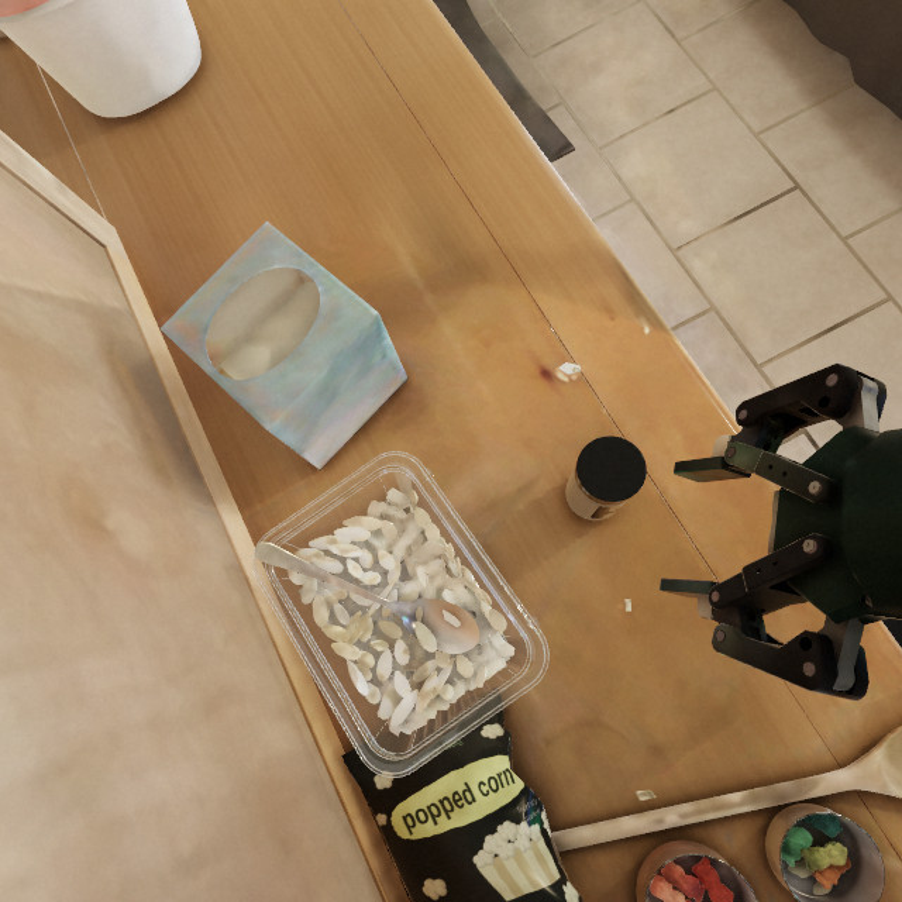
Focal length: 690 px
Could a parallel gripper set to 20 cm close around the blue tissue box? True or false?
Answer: True.
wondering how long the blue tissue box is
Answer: 16.3 cm.
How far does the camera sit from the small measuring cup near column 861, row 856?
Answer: 44.7 cm.
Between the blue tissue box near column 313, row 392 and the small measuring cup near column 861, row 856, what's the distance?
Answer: 47.0 cm.
